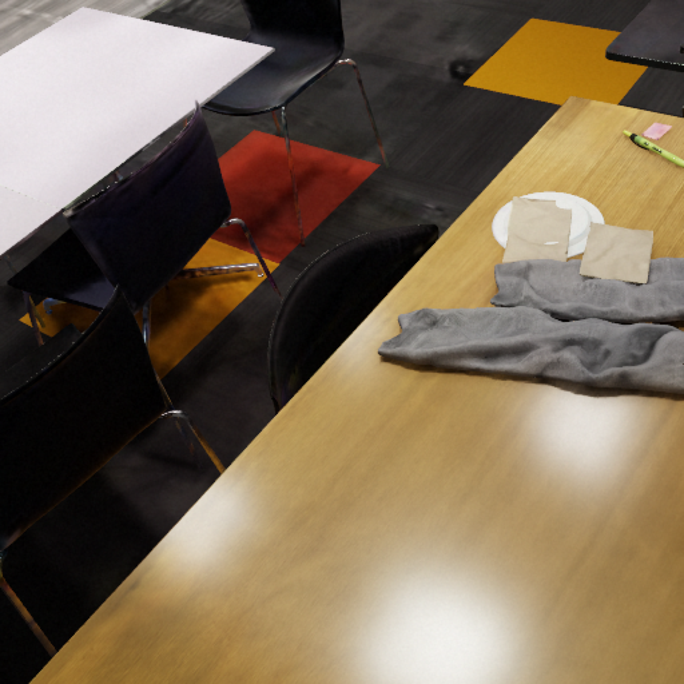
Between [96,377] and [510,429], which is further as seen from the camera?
[96,377]

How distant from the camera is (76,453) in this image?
150.8 cm

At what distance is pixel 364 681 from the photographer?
92.8 cm

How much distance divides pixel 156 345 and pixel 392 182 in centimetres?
102.8

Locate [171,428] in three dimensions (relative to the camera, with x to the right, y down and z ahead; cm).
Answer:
(-46.9, 23.7, 226.7)

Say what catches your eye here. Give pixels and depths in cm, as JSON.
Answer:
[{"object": "chair", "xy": [293, 27], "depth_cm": 271.7}, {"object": "yellow-green pen", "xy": [657, 150], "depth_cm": 152.6}, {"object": "beige napkin", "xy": [612, 253], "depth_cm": 134.7}, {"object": "grey sweatpants", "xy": [448, 342], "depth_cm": 124.7}]

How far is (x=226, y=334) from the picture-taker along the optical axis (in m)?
2.497

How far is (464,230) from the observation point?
1463 mm

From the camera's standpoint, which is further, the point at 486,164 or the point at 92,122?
the point at 486,164

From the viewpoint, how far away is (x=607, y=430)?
3.668ft

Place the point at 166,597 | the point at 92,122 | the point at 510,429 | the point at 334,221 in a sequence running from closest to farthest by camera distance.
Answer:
the point at 166,597 → the point at 510,429 → the point at 92,122 → the point at 334,221

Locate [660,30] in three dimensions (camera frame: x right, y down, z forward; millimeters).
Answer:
(651, -637, 1683)

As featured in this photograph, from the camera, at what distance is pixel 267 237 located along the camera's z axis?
2.802 m

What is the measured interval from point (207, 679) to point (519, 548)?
1.321 ft

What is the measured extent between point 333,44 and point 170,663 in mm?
2147

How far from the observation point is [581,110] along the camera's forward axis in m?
1.678

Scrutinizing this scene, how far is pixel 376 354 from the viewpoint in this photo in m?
1.282

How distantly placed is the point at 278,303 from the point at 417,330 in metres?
1.326
